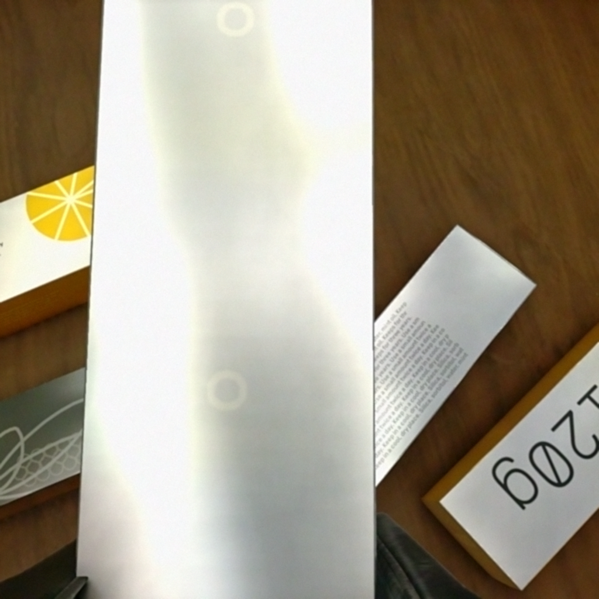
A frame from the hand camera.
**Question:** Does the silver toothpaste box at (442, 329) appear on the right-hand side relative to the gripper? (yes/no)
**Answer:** yes

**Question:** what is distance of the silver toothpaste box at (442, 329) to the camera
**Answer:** 10.8 in

